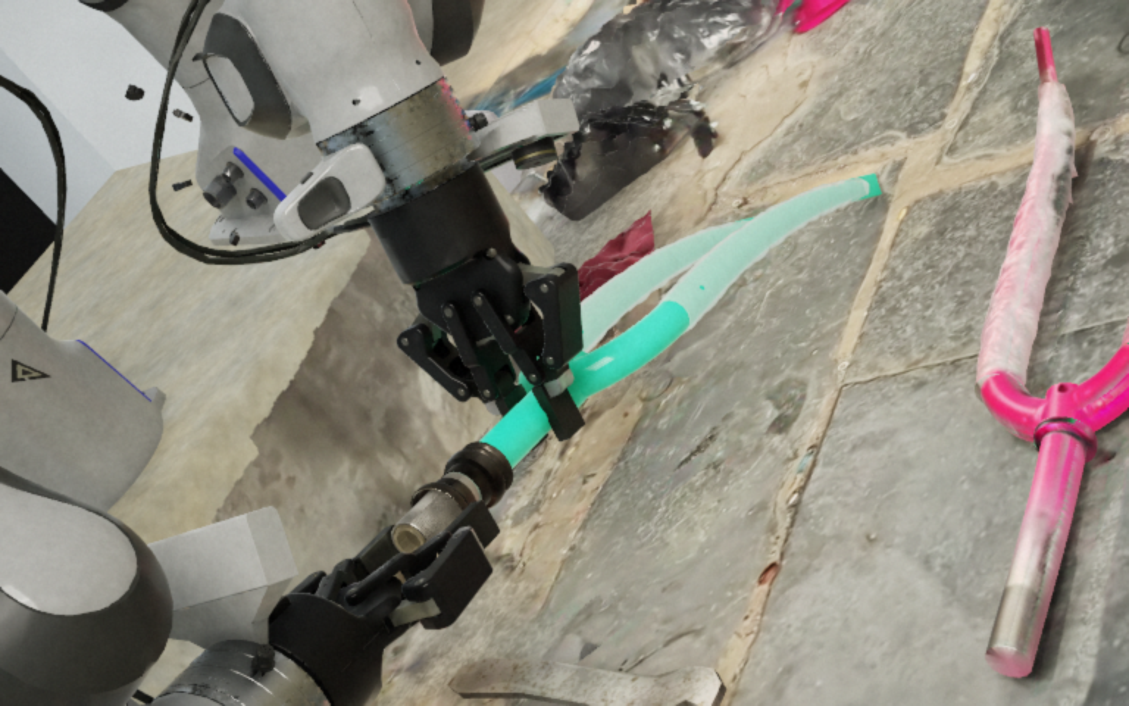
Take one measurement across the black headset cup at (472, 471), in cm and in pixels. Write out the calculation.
Real span ≈ 3.7 cm
Opposite edges: (450, 457), (503, 492)
Span in the image = √((503 − 450)² + (492 − 457)²) = 64 px
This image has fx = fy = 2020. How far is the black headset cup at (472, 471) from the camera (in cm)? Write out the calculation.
Distance = focal length × real span / span in the image = 2020 × 3.7 / 64 = 116.8 cm
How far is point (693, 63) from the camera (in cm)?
187.8
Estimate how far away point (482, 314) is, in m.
1.209
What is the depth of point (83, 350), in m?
1.516
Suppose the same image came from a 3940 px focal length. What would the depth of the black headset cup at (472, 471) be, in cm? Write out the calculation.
Distance = focal length × real span / span in the image = 3940 × 3.7 / 64 = 227.8 cm
